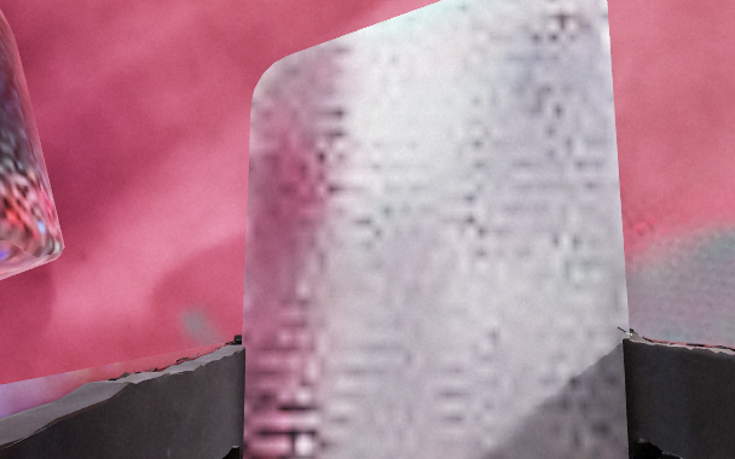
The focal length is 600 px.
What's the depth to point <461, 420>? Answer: Around 0.063 m.
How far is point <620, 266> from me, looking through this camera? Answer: Around 0.065 m.
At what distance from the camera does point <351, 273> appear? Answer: Around 0.065 m.
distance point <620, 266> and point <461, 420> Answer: Around 0.024 m.
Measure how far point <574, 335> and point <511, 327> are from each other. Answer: Around 0.007 m.
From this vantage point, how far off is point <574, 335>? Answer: Around 0.064 m.
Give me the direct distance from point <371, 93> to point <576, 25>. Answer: Around 0.025 m.
